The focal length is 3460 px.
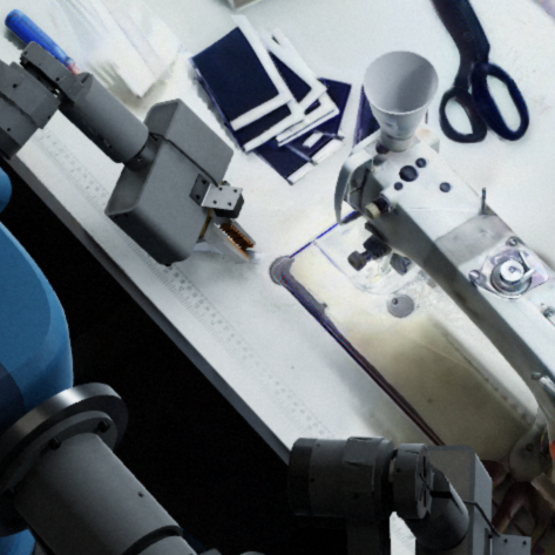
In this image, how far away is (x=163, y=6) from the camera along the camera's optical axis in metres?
3.605

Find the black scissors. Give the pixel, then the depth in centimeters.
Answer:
(457, 6), 359.1 centimeters

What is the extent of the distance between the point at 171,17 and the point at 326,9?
0.161 m

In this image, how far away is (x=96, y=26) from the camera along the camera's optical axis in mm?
3577

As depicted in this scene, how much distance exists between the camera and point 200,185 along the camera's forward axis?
3.357 m

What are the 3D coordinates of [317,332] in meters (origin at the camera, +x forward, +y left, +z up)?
(3.403, -0.039, -0.054)

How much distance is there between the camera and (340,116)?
352.4cm

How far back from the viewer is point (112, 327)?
423.2 cm

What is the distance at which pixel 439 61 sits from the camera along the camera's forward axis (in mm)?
3565

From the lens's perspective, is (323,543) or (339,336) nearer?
(339,336)

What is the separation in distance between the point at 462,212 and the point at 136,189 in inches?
12.68

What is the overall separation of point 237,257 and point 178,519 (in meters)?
0.791

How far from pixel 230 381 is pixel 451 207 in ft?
1.010

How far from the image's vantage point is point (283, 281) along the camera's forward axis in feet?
11.265

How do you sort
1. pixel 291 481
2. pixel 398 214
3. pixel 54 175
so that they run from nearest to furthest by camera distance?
pixel 291 481, pixel 398 214, pixel 54 175

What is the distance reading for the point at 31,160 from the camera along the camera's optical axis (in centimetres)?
351.1

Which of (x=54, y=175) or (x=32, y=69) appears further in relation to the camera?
(x=54, y=175)

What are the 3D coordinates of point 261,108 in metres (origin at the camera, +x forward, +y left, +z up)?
(3.514, 0.017, 0.172)
